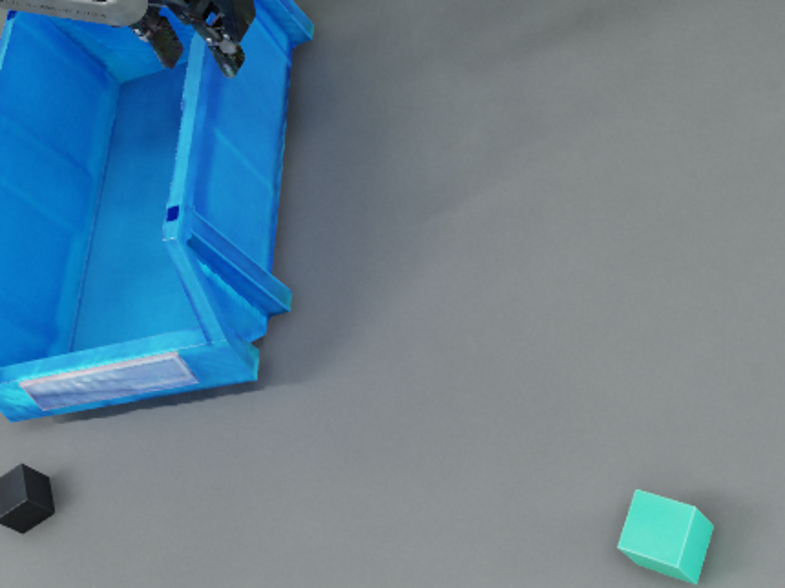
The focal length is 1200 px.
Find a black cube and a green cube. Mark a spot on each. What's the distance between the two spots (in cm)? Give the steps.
Black cube: at (30, 488), depth ≈ 95.9 cm
Green cube: at (676, 539), depth ≈ 65.8 cm
Gap in the image plane ≈ 41.3 cm
Depth gap = 95.9 − 65.8 = 30.1 cm
Distance = √(gap in the image plane² + depth gap²) = √(41.3² + 30.1²) = 51.1 cm
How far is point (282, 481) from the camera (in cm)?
86.4
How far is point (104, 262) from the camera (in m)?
1.09
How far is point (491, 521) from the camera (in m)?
0.76
